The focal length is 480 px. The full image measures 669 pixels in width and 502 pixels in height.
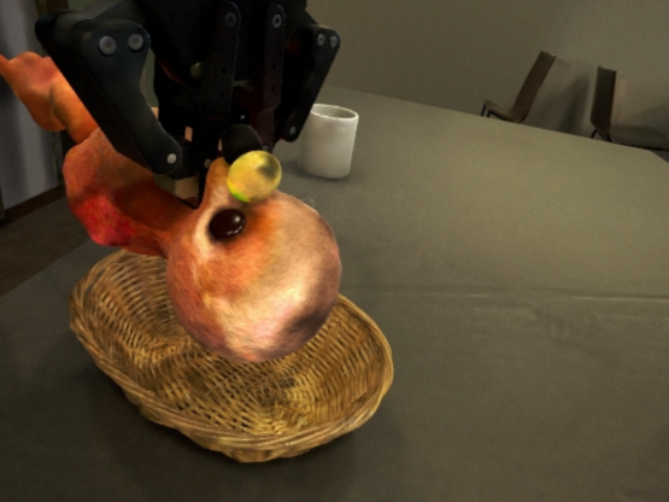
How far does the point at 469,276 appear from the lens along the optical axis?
0.529m

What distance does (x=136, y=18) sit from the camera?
6.28 inches

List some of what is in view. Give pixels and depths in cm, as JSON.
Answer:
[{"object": "pink plush toy", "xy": [273, 251], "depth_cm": 18.8}, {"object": "white cup", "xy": [320, 128], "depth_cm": 69.3}, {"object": "wicker basket", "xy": [260, 442], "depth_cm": 23.1}]

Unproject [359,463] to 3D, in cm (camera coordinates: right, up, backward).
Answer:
(1.6, -13.1, -29.9)

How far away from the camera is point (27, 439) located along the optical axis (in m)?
0.282

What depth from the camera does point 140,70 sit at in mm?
158

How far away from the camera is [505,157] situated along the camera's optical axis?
1.021 metres

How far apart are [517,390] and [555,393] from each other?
0.104 feet

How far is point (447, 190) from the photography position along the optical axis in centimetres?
77.4

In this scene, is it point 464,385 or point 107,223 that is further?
point 464,385

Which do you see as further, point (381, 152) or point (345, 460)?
point (381, 152)

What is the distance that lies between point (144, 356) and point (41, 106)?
0.568ft

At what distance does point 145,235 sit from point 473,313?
334 mm

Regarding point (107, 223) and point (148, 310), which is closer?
point (107, 223)

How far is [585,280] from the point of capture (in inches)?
22.22

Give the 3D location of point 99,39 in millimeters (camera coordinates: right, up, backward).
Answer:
(-70, 63, -144)

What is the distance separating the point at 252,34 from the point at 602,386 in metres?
0.386

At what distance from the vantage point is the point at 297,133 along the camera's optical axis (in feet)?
0.785
